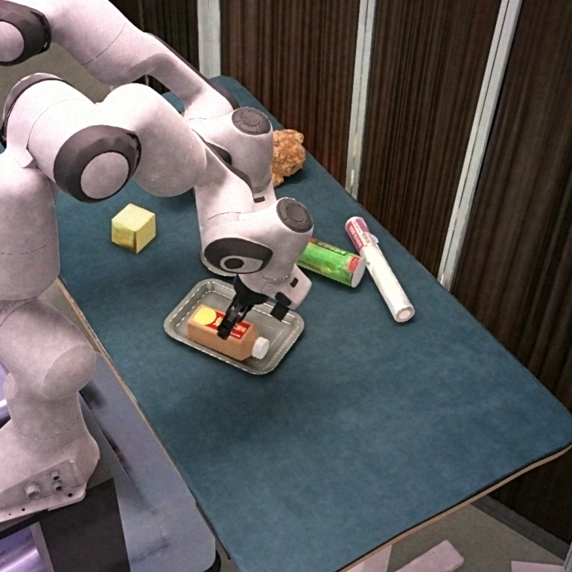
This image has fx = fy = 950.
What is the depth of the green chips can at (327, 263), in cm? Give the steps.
True span ≈ 6.4 cm
Opposite edges: (323, 275), (334, 246)
Span in pixels = √((334 - 323)² + (275 - 246)²) = 31 px
Distance from the camera = focal length × true span / span in pixels = 950 × 6.4 / 31 = 196.1 cm
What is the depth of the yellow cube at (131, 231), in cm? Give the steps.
True span ≈ 9.3 cm
Opposite edges: (123, 247), (143, 208)
Span in pixels = √((143 - 123)² + (247 - 208)²) = 44 px
Distance from the camera = focal length × true span / span in pixels = 950 × 9.3 / 44 = 200.8 cm
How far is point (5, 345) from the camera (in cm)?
135.7
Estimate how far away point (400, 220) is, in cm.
222.1
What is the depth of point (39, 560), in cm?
191.9
